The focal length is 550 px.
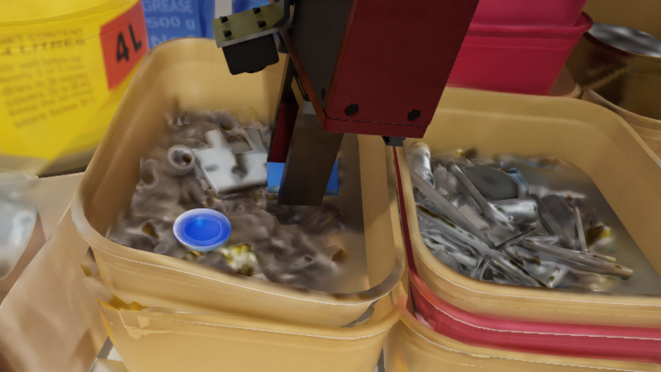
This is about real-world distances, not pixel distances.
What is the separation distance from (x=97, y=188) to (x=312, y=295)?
0.379 feet

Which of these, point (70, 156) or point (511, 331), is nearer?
point (511, 331)

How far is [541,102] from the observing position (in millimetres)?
391

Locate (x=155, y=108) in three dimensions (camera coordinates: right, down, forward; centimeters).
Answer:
(-11.3, -5.0, 35.5)

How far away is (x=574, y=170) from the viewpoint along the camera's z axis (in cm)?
39.5

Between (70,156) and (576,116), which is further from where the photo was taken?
(576,116)

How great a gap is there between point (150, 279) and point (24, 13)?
165 millimetres

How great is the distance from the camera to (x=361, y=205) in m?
0.33

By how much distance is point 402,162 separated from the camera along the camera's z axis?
30.2 centimetres

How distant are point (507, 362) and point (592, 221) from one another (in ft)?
0.43

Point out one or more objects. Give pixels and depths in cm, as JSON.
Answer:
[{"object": "grey bracket", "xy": [250, 173], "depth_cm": 33.7}]

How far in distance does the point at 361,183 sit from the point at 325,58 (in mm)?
153

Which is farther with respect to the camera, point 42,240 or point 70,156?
point 70,156

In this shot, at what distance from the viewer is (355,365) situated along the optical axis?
269 millimetres

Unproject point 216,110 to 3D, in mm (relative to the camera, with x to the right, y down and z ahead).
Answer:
(-83, -55, 401)

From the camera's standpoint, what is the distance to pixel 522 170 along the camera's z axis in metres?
0.39

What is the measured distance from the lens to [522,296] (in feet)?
0.75

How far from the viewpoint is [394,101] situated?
0.20 metres
